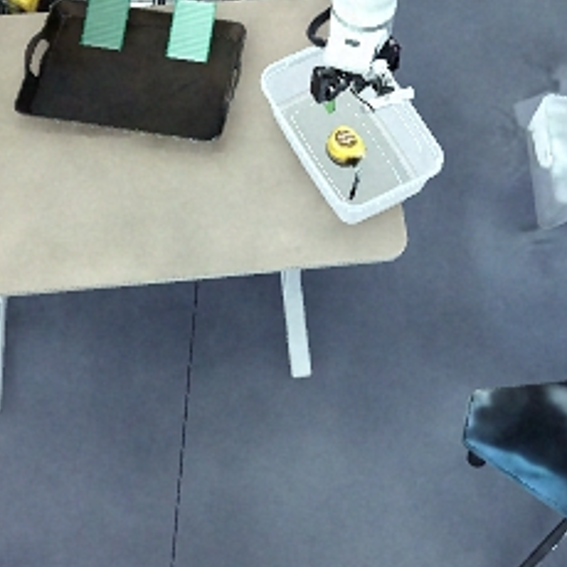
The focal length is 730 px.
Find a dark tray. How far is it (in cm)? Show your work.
Position in the image: (186, 109)
Edge pixels: (25, 53), (236, 84)
Apparent size = √((236 - 25)² + (84 - 53)²) = 213 px
Real size ≈ 40.0 cm
Depth = focal length × real size / apparent size = 730 × 40.0 / 213 = 137.1 cm
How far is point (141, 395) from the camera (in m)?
2.05
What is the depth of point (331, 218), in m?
1.30
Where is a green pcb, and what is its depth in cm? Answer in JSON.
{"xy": [114, 16], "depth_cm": 143.1}
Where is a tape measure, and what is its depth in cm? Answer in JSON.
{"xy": [348, 149], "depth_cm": 130.7}
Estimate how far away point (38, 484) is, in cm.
193.8
